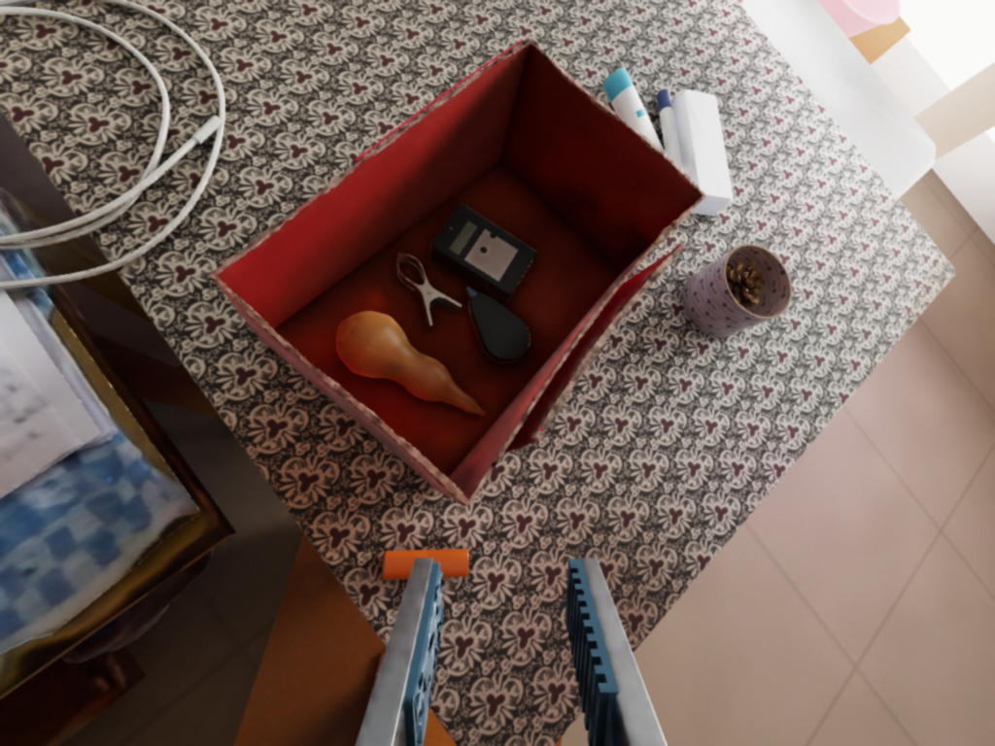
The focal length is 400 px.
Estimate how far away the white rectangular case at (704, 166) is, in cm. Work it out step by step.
Physical size ≈ 14.6 cm
Opposite edges: (692, 90), (713, 215)
Size in pixels = √((713 − 692)² + (215 − 90)²) = 127 px
Depth = focal length × physical size / size in pixels = 400 × 14.6 / 127 = 46.0 cm
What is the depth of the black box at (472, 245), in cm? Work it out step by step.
Physical size ≈ 8.4 cm
Opposite edges: (442, 227), (522, 277)
Size in pixels = √((522 − 442)² + (277 − 227)²) = 94 px
Depth = focal length × physical size / size in pixels = 400 × 8.4 / 94 = 35.7 cm
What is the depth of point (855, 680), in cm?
119.3
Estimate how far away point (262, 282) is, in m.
0.26
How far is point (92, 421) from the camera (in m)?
0.29
